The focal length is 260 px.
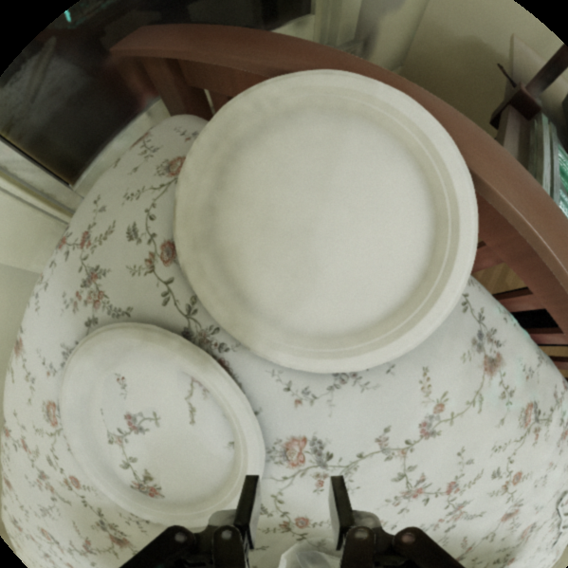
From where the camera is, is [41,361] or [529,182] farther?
[41,361]

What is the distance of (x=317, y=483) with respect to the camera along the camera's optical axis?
0.215 metres

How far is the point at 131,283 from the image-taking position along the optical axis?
24.0 cm

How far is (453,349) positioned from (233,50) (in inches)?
14.74

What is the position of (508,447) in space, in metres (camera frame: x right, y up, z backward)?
(0.301, -0.211, -0.200)

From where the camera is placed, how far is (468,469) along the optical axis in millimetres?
203

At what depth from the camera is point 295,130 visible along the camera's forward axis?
183 mm

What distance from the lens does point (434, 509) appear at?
0.664ft

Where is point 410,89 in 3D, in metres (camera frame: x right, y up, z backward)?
(0.102, 0.167, -0.157)

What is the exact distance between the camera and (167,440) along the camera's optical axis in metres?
0.221

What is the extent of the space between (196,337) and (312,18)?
2.941ft

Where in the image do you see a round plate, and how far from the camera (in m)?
(203,486), 0.216 m

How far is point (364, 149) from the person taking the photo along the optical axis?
6.74 inches

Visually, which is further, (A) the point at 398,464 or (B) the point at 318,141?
(A) the point at 398,464

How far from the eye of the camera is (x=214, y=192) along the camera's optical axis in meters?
0.219

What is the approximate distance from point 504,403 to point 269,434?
294 mm

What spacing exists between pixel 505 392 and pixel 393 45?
1512mm

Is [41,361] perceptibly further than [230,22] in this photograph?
No
